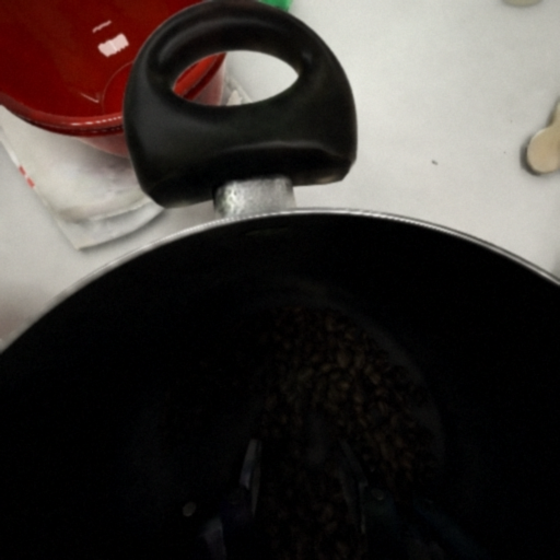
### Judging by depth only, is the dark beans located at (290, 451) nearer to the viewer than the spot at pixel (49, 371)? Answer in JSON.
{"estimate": false}

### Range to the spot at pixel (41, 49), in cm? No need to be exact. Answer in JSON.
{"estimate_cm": 15}

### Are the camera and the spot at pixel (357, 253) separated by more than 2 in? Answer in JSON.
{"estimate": true}

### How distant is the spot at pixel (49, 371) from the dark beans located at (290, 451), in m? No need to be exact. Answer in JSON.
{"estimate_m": 0.14}

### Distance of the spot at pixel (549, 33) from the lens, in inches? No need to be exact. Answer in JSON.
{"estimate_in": 8}

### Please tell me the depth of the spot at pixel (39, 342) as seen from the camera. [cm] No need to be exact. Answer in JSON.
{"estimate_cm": 6}

